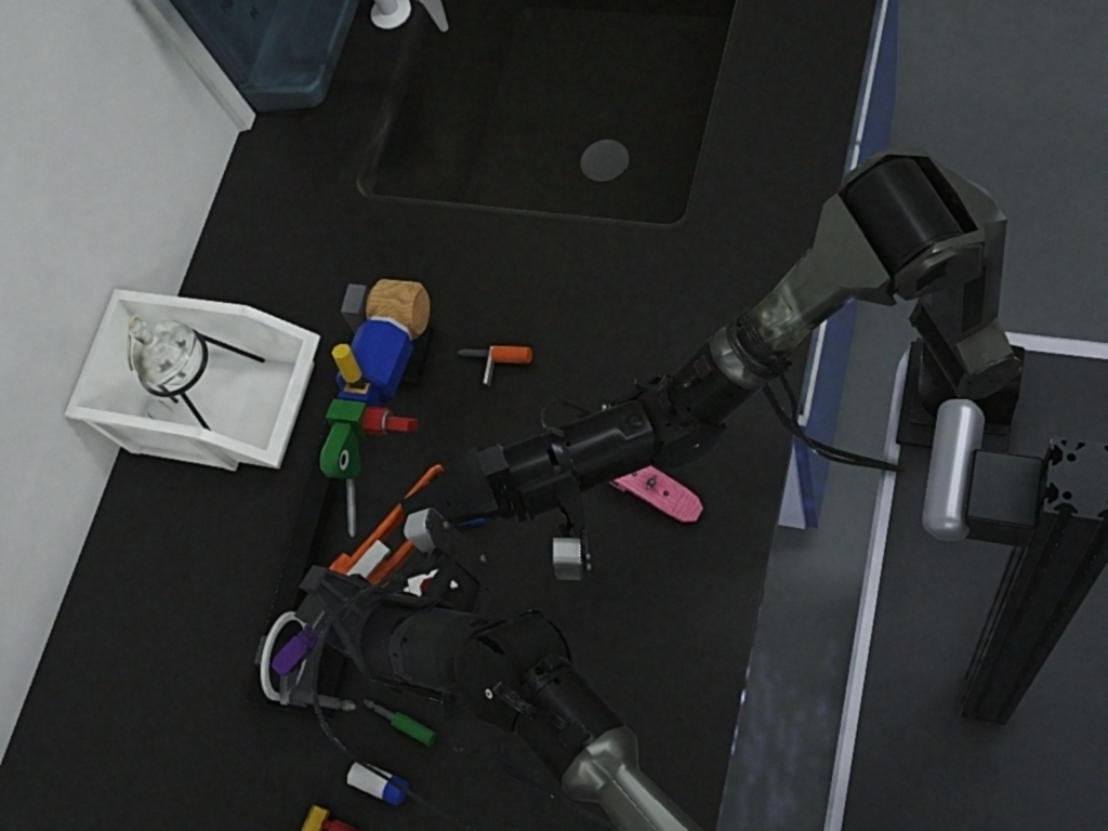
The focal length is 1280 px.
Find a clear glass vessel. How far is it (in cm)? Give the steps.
Location: (161, 350)
Edge pixels: (133, 352), (200, 352)
Span in pixels = 200 − 133 = 67 px
Real span ≈ 6.7 cm
Distance = focal length × real span ÷ span in pixels = 1280 × 6.7 ÷ 67 = 128.0 cm
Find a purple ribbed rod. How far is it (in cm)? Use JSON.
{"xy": [291, 653], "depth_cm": 101.6}
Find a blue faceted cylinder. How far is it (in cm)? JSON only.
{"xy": [377, 364], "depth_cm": 123.1}
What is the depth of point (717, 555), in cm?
126.0
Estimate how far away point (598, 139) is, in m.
1.83
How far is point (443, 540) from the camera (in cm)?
94.9
